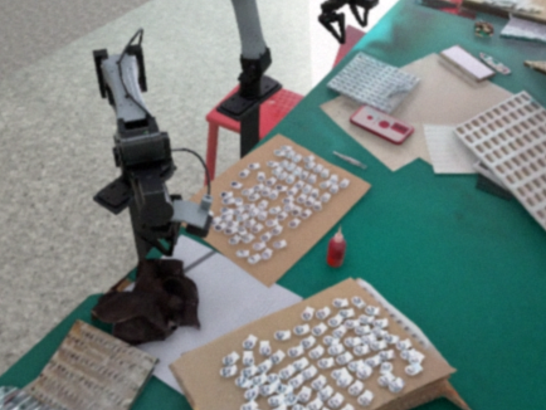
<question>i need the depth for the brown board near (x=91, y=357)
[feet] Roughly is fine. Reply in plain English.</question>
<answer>The camera sees the brown board near (x=91, y=357) at a depth of 4ft.</answer>
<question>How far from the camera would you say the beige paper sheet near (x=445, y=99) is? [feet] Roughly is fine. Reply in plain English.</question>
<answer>The depth of the beige paper sheet near (x=445, y=99) is 6ft.</answer>
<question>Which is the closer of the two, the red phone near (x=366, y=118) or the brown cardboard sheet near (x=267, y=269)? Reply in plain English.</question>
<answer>The nearer to the camera, of the red phone near (x=366, y=118) and the brown cardboard sheet near (x=267, y=269), is the brown cardboard sheet.</answer>
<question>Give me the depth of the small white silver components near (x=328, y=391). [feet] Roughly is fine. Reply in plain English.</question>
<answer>In camera coordinates, the small white silver components near (x=328, y=391) has a depth of 4ft.</answer>
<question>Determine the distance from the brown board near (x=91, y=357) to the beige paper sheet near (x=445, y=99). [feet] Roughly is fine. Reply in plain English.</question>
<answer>The 3D distance between the brown board near (x=91, y=357) and the beige paper sheet near (x=445, y=99) comes to 4ft.</answer>
